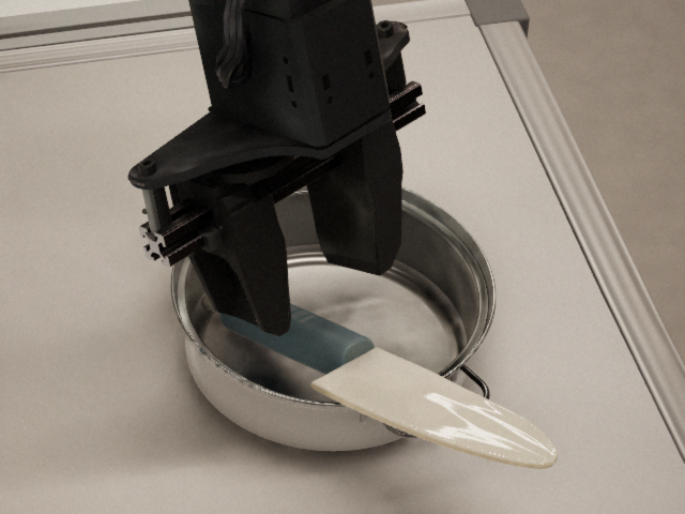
Question: Is the blue handled utensil at (329, 348) out past 500 millimeters from the camera? True or false?
Answer: true

Question: Is the camera more than 2000 millimeters away from point (231, 381)? True or false?
Answer: false

Question: Could you work out the distance between point (597, 8) and the blue handled utensil at (329, 348)?
Answer: about 1405 millimeters

Question: What is the depth value of point (376, 483)?
Answer: about 817 millimeters

Question: Find the depth of point (276, 513).
Answer: about 807 millimeters

